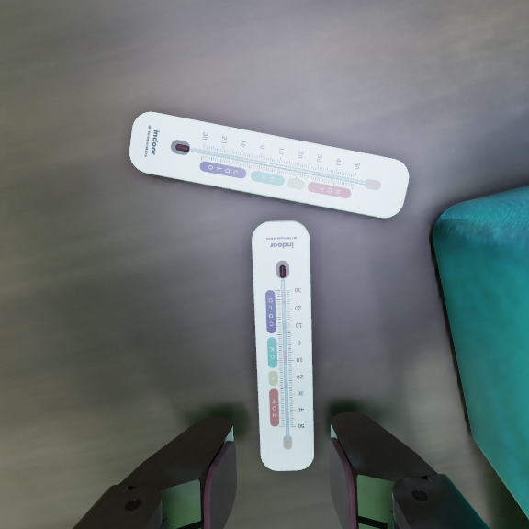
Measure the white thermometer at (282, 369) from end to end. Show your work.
Physical size ≈ 14.3 cm
Edges: (280, 220), (285, 471)
Size in the image = √((285 − 280)² + (471 − 220)²) = 251 px
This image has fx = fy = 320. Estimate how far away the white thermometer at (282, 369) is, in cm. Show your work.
Depth = focal length × physical size / size in the image = 320 × 14.3 / 251 = 18.2 cm
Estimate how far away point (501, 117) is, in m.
0.169
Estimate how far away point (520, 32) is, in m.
0.164
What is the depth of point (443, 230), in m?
0.158
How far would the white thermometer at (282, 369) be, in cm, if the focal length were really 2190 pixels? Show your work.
Depth = focal length × physical size / size in the image = 2190 × 14.3 / 251 = 124.8 cm
